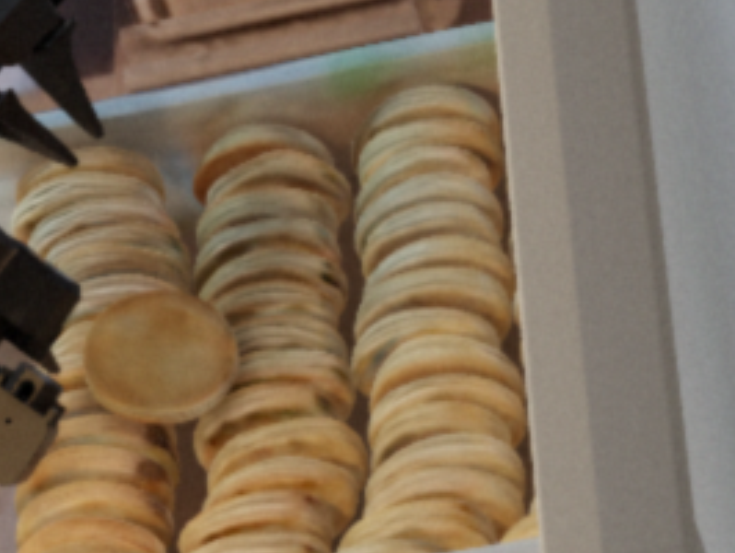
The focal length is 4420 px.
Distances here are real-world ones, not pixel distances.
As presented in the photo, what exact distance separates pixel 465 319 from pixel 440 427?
93mm

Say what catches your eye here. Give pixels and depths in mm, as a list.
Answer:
- loose cookie (142, 369): 2767 mm

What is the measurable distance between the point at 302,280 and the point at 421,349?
4.78 inches

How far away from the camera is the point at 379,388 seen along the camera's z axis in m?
2.76

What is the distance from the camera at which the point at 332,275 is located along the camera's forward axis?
111.78 inches

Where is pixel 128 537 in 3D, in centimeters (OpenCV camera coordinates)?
(-14.8, 16.2, 273.3)

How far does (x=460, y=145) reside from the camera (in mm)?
2860

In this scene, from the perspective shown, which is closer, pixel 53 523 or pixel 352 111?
pixel 53 523

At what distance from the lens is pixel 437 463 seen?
2705 millimetres

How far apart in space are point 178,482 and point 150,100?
26.5 cm

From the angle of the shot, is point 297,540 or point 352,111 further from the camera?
point 352,111

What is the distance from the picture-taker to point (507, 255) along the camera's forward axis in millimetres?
2894

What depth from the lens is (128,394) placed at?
108.48 inches

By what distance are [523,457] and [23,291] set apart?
38.2 centimetres

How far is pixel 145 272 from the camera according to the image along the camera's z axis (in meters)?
2.85

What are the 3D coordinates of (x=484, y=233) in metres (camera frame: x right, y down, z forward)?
(0.075, -0.027, 2.823)

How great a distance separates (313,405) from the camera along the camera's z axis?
2768mm
